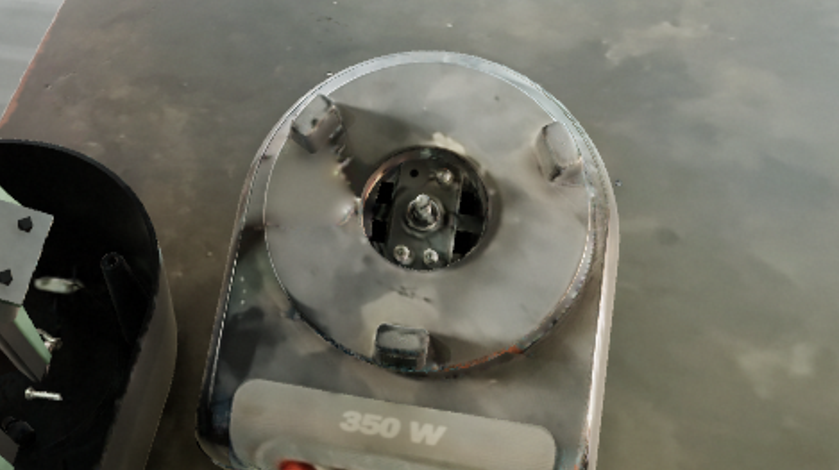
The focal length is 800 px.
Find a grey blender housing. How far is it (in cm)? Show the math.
Pixel: (430, 395)
Edges: (231, 245), (611, 314)
Apparent span = √((611 - 231)² + (314 - 245)²) = 386 px
Real span ≈ 13.3 cm
Distance from the camera = focal length × real span / apparent span = 800 × 13.3 / 386 = 27.6 cm
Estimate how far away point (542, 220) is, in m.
0.27
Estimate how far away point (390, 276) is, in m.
0.27
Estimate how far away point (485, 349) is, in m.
0.26
